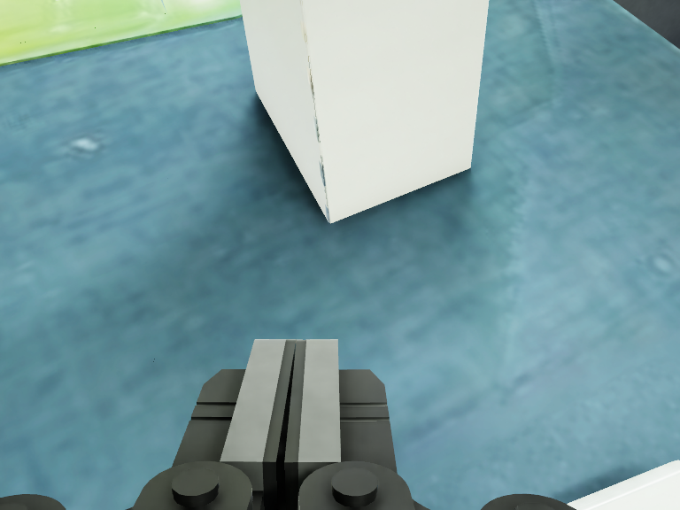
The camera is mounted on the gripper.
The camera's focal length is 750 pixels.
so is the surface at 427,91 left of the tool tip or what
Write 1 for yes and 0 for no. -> 0
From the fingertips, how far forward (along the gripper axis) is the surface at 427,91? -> 229 millimetres in the pointing direction.
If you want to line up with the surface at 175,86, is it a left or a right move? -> The surface at 175,86? left.
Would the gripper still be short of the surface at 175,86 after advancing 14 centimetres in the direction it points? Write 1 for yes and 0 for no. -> 1
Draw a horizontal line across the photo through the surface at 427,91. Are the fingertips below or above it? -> In the photo, the fingertips are below the surface at 427,91.
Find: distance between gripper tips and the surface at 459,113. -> Distance is 254 millimetres.
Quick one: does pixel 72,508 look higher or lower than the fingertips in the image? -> Pixel 72,508 is lower in the image.
